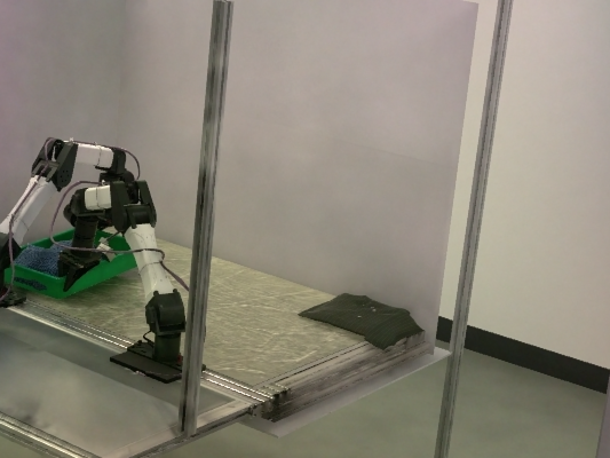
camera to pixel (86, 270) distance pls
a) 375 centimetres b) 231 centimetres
a) 375 centimetres
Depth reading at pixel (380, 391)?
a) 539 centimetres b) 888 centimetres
a) 539 centimetres
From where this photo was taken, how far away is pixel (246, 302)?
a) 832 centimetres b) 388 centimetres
b) 388 centimetres
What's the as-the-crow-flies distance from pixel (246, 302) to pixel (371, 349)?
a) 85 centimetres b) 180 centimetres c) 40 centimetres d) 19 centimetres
c) 40 centimetres
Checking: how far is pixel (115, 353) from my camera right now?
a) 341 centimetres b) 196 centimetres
a) 341 centimetres
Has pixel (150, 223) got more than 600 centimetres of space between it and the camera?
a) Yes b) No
b) No
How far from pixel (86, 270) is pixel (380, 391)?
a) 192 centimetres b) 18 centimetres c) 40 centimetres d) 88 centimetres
a) 192 centimetres
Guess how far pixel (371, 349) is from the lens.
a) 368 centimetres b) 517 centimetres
a) 368 centimetres
